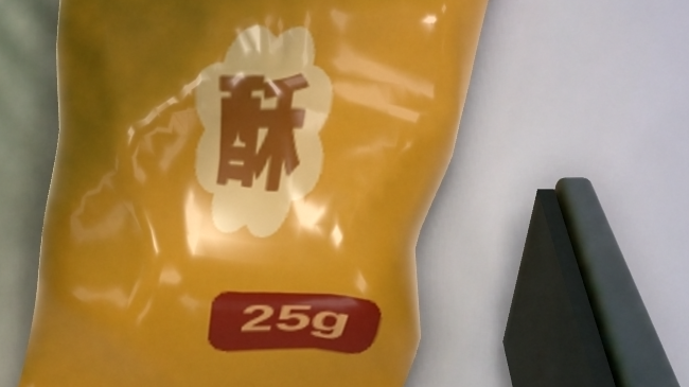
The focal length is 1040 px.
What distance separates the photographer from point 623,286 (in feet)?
0.37

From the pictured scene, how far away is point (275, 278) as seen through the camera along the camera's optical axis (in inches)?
5.24

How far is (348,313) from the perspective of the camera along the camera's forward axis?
0.440 ft

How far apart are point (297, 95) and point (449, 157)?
0.03m

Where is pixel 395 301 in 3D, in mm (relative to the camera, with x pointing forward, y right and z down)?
(136, 7, 14)

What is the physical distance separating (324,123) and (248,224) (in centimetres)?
1.6

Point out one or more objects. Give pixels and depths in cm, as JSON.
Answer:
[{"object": "orange snack packet", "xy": [271, 324], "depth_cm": 13.5}]

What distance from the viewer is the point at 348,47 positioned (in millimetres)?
136

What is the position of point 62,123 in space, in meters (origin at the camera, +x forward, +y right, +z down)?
(0.138, -0.038, -0.009)

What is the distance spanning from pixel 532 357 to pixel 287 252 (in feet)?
0.11

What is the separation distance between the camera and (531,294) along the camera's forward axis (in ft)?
0.42

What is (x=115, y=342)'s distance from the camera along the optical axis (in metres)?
0.14

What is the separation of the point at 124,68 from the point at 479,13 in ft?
0.16

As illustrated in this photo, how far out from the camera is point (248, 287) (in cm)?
13.3

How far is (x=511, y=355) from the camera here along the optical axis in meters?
0.14
